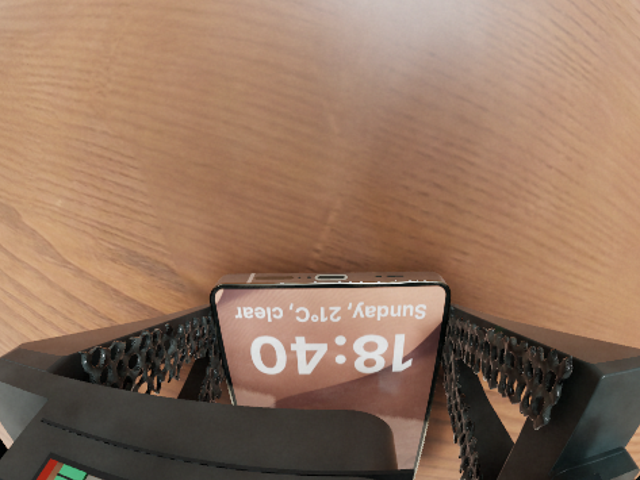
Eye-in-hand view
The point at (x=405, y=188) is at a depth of 0.10 meters.
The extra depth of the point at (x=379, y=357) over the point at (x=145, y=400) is 0.07 meters.
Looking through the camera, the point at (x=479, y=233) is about 0.10 meters away.
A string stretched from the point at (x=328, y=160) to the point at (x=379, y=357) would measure 0.06 meters.
